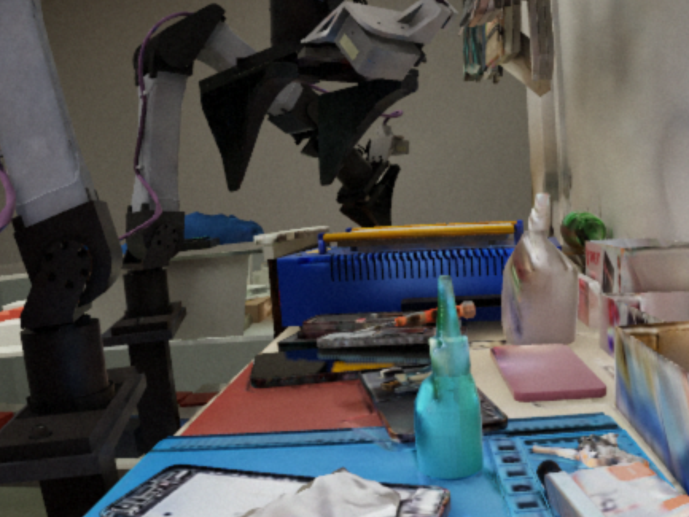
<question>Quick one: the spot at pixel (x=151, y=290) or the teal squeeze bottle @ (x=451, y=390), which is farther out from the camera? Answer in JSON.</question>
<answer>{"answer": "spot at pixel (x=151, y=290)"}</answer>
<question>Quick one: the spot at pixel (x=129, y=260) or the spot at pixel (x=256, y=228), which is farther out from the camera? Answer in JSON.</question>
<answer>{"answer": "spot at pixel (x=256, y=228)"}</answer>
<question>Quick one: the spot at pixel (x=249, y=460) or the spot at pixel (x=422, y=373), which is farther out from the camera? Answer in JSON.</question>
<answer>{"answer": "spot at pixel (x=422, y=373)"}</answer>
